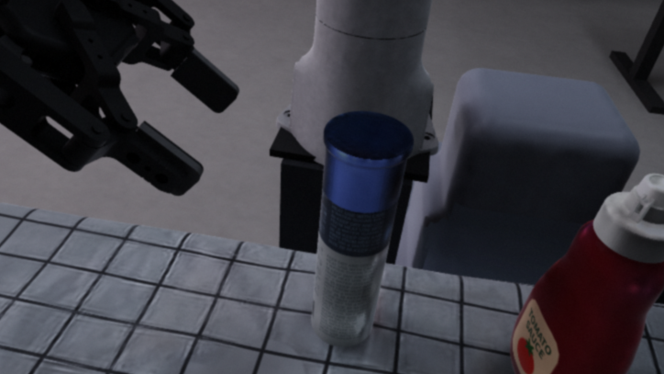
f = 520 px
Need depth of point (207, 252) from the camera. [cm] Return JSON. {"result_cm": 43.4}
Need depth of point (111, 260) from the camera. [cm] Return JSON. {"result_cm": 41.9}
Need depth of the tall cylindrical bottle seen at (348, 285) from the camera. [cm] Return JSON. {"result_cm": 33.1}
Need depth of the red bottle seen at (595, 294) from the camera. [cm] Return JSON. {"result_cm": 27.9}
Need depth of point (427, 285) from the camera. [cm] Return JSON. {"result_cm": 42.2}
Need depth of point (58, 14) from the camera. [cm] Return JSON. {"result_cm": 23.6}
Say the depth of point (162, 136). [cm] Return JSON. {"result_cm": 24.8}
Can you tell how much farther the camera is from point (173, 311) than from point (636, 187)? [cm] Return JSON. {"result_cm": 12.2}
